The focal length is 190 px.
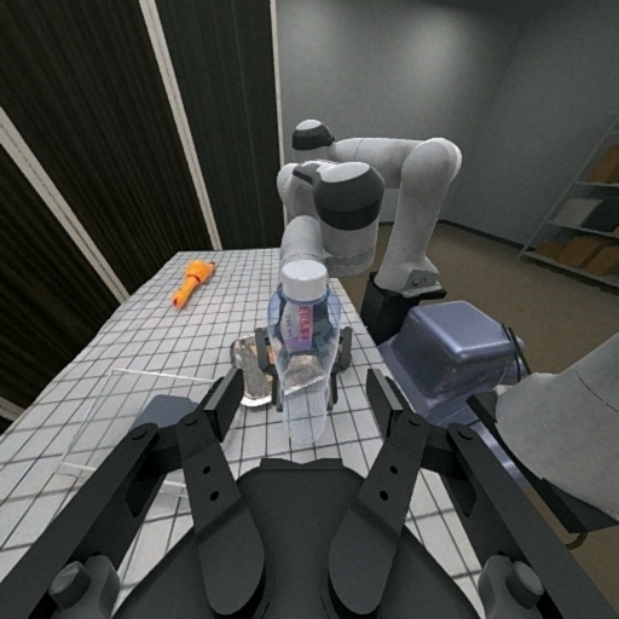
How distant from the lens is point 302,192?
0.401 meters

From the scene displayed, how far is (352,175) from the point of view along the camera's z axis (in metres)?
0.240

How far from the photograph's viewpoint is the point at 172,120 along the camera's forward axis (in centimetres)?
91.8

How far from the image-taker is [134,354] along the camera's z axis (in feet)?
1.471

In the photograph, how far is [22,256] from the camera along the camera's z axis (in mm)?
669

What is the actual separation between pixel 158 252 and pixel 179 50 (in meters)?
0.882

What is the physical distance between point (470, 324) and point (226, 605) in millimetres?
643

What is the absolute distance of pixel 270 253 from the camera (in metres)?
0.947

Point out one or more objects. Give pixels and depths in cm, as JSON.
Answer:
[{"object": "clear plastic bottle", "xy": [304, 383], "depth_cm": 15.9}, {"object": "rubber chicken", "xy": [194, 277], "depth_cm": 65.9}]

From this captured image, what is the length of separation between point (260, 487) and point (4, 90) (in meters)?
1.232

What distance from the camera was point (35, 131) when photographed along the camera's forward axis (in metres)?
0.621

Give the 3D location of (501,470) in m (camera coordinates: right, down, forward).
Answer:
(0.067, 0.057, 0.067)

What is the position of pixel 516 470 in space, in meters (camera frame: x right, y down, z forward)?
(0.603, 0.469, 0.554)

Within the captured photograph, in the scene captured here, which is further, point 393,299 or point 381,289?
point 381,289

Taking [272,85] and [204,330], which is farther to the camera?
[272,85]

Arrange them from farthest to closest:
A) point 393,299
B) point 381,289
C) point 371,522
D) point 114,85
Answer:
point 114,85 > point 381,289 > point 393,299 > point 371,522

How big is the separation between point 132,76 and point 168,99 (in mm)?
137

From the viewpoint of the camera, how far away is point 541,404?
0.269 meters
